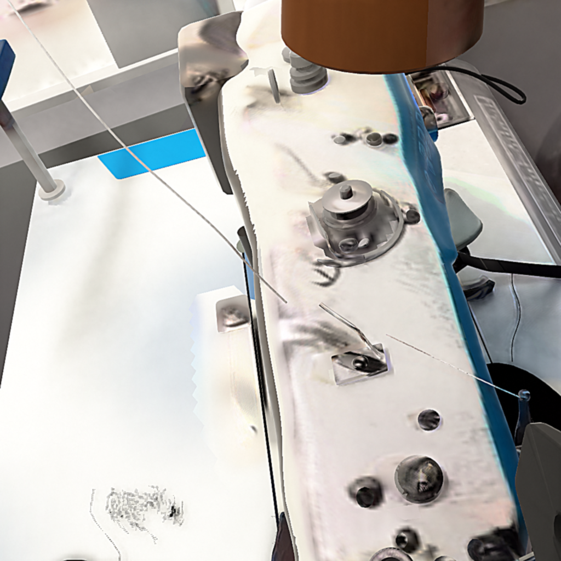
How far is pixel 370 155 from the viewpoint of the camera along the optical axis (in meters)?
0.361

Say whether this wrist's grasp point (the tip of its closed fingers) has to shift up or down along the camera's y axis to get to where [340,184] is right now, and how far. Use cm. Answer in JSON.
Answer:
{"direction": "up", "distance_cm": 7.7}

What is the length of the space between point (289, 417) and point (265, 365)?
37 millimetres

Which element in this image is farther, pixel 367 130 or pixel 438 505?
pixel 367 130

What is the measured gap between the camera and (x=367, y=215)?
31.9cm

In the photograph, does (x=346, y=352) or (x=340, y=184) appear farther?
(x=340, y=184)

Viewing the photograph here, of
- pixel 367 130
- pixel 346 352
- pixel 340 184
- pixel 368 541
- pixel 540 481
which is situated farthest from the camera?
pixel 367 130

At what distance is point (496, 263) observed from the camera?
1.631 ft

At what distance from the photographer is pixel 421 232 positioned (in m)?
0.317

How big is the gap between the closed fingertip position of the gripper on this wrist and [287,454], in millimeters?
158

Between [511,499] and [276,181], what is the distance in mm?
204

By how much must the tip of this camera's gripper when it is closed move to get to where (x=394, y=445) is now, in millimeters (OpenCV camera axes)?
(46, 32, 138)

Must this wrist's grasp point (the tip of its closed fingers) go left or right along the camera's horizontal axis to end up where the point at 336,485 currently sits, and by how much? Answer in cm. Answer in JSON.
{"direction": "right", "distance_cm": 2.4}

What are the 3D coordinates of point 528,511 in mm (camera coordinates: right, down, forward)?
(41, 38, 110)

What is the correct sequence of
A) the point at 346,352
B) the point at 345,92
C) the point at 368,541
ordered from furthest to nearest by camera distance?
the point at 345,92 > the point at 346,352 > the point at 368,541

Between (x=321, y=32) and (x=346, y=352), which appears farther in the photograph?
(x=346, y=352)

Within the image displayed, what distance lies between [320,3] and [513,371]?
0.343 m

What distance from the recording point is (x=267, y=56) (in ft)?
1.481

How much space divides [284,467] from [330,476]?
0.92 inches

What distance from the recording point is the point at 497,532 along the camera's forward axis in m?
0.221

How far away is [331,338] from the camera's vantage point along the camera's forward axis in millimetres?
288

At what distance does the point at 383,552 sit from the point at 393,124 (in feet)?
0.800

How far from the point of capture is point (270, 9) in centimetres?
48.7

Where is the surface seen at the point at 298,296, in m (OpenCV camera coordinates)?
(0.008, 0.007, 0.309)

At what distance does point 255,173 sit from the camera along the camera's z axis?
37.8cm

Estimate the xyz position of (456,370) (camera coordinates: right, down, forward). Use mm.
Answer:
(71, 36, 266)

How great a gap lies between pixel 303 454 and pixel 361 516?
0.115ft
